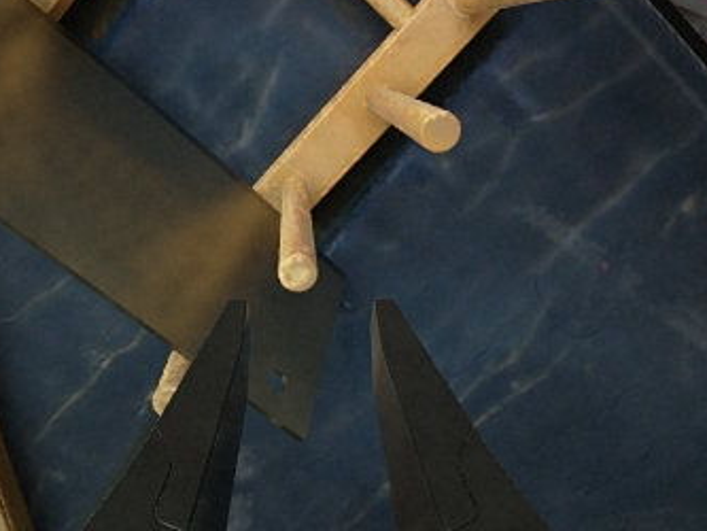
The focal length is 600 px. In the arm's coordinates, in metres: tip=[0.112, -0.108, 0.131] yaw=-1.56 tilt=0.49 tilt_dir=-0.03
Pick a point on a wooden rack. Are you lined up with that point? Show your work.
Wooden rack: pixel (300, 168)
Where the gripper would land: (300, 203)
Gap right in the image: about 0.000 m
Gap up in the image: about 0.013 m
Image right, in the arm's axes = (cos(yaw), sin(yaw)) = (cos(-1.56), sin(-1.56)) = (0.011, -1.000)
Image up, in the arm's axes = (-sin(yaw), cos(yaw)) = (1.000, 0.011)
Move = gap right * image right + gap up * image up = 0.000 * (0.011, -1.000) + 0.013 * (1.000, 0.011) = (0.013, 0.000) m
New position = tip + move = (0.112, -0.108) + (0.013, 0.000) = (0.125, -0.108) m
Length of the move = sqrt(0.013^2 + 0.000^2) = 0.013 m
Lined up (within 0.02 m)? 0.013 < 0.02, so yes
